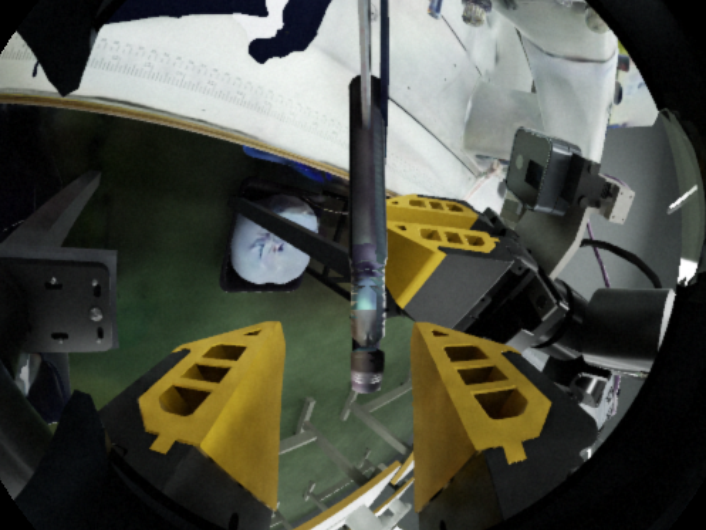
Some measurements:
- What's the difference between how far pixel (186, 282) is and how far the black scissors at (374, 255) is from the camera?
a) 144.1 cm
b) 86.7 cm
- b
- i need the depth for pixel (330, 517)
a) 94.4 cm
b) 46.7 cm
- a
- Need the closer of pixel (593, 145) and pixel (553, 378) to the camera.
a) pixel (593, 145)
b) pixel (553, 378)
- b
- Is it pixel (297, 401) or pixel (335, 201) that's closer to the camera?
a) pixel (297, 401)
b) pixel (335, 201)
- b
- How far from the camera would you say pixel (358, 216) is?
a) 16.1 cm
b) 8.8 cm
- b
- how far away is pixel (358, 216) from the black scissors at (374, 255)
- 1.3 cm.
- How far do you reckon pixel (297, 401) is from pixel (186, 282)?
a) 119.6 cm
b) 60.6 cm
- a
